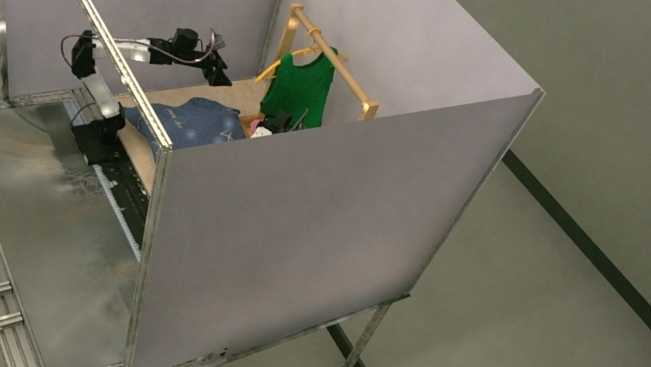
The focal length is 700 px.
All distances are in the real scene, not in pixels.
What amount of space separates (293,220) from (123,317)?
70.3 cm

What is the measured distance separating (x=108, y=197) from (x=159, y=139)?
1165mm

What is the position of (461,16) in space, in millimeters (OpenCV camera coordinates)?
(406, -496, 2114)

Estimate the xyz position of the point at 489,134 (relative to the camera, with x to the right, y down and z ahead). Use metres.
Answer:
(0.452, -0.135, 1.939)

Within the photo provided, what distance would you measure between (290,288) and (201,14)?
1.273m

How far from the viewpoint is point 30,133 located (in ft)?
8.228

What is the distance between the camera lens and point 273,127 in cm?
241.2

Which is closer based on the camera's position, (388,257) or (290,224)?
(290,224)

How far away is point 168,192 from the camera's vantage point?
1441 mm

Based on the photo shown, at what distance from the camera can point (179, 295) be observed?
1.766 meters

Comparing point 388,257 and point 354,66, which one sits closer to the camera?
point 388,257

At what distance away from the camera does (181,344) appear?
1.969m

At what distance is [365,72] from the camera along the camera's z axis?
100.29 inches

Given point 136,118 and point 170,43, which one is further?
point 136,118

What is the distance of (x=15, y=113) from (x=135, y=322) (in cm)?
119.0

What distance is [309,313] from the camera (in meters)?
2.267

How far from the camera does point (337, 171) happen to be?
1.699 m
